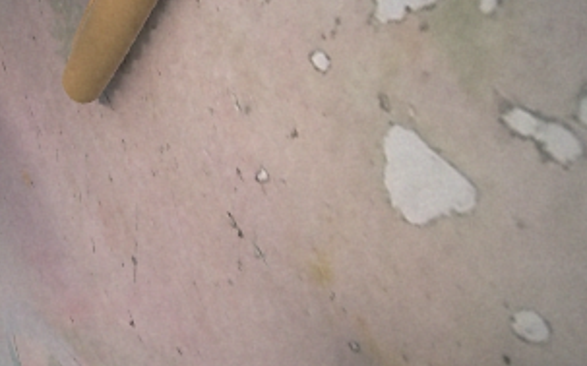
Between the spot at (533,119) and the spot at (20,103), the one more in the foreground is the spot at (533,119).
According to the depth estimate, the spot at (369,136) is 0.166 metres from the camera.
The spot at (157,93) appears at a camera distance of 0.218 metres.
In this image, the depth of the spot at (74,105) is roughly 0.257 metres.
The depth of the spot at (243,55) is 0.187 metres.
